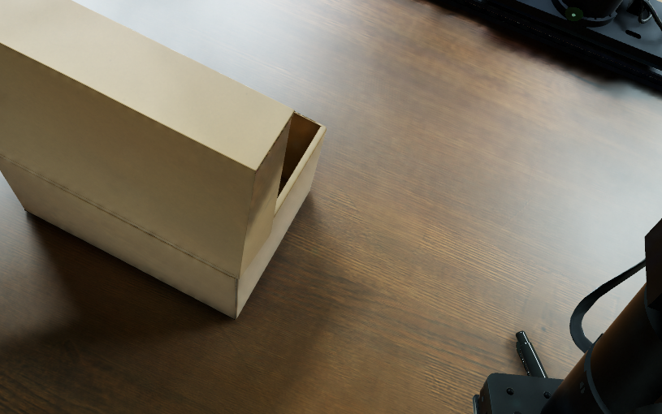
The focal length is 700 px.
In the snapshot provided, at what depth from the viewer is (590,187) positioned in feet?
2.102

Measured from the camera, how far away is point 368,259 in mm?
578

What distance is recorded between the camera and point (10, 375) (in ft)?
1.633

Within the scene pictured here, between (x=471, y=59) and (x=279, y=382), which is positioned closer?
(x=279, y=382)

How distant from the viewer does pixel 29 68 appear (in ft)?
1.138

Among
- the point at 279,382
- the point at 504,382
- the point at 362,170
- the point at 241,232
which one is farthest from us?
the point at 362,170

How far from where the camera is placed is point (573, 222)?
623mm

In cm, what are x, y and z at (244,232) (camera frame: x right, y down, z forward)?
(-4.8, 1.4, 38.6)

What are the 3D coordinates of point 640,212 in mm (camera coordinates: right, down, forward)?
(282, 5, 637)

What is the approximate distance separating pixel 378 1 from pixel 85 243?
368mm

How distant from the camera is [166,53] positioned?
1.150ft

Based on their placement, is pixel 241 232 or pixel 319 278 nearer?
pixel 241 232

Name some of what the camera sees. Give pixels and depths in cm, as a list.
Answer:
- brown cardboard container (150, 138): 34.9 cm

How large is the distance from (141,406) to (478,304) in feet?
0.909

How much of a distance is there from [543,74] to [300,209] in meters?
0.288

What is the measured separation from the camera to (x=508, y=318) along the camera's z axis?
57.3 centimetres

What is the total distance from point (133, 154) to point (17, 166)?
0.448ft

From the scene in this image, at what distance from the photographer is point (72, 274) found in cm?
53.6
